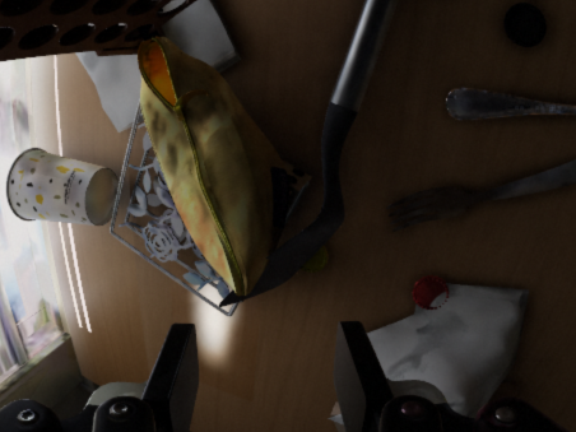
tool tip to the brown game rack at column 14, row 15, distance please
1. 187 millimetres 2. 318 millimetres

1

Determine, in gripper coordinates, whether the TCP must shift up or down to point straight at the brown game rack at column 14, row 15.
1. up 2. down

1

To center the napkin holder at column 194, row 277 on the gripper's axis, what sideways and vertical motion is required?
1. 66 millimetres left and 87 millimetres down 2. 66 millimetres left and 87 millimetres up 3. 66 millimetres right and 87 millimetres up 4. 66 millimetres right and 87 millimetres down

1

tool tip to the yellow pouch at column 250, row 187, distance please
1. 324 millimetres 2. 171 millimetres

2

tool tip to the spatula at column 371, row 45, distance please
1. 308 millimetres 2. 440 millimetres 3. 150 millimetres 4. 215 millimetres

4

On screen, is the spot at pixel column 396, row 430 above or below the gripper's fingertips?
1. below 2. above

1

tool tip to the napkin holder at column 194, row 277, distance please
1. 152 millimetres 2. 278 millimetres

2

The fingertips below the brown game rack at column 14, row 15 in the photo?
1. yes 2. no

1

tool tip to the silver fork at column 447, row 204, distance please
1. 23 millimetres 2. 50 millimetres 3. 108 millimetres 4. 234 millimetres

4

